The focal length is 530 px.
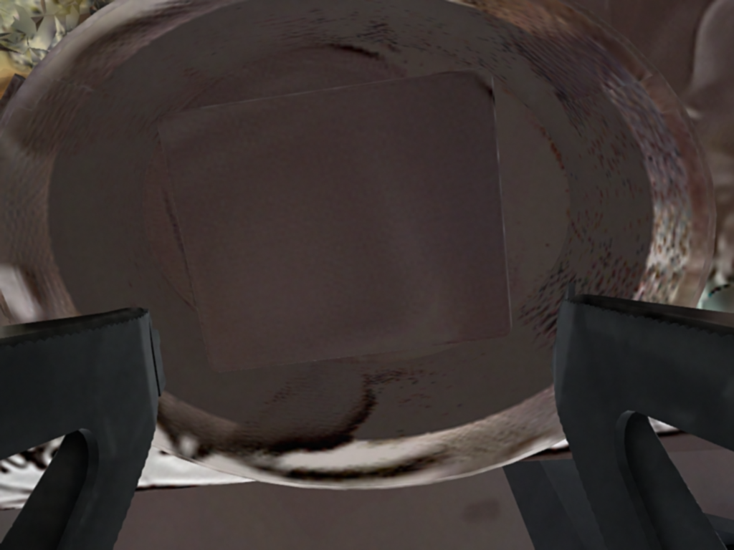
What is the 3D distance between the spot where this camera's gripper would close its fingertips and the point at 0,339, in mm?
43

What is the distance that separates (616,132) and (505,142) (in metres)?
0.05

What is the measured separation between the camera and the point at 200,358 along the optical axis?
20.7 cm

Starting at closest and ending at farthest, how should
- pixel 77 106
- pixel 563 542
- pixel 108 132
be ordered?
pixel 77 106 → pixel 108 132 → pixel 563 542

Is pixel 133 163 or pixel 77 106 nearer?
pixel 77 106

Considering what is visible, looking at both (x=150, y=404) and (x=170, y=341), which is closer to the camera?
(x=150, y=404)

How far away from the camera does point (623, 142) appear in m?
0.17

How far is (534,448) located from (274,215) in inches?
4.31

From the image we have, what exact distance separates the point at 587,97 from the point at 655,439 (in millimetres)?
134

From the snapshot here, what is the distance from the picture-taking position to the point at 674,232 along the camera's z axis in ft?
0.51

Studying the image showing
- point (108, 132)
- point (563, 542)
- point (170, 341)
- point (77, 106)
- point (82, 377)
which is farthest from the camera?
point (563, 542)

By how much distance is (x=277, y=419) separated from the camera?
0.19 meters

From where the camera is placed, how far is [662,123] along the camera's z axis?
142 mm

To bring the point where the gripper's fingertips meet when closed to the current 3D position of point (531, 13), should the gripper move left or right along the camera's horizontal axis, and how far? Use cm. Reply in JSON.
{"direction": "right", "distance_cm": 4.4}

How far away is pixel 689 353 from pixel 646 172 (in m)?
0.14

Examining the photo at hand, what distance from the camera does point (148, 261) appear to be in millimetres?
222

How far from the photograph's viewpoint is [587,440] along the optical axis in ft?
0.21

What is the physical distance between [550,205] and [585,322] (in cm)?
16.8

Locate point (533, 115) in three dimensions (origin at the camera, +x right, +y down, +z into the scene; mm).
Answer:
(66, -63, 212)

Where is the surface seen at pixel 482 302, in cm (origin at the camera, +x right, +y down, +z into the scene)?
(4.0, 0.9, 18.3)

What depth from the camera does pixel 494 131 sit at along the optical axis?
0.17 m

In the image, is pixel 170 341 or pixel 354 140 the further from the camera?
pixel 170 341

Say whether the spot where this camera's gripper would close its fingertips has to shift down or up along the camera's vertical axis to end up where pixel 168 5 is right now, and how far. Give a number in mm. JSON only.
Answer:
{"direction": "up", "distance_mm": 80}

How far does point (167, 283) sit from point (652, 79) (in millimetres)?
190

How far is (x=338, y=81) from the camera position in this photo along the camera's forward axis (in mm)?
210

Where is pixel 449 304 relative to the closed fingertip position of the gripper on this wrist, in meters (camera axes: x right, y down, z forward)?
(0.030, 0.001, 0.110)

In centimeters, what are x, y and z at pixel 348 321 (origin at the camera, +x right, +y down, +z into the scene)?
(-0.7, 1.6, 18.6)
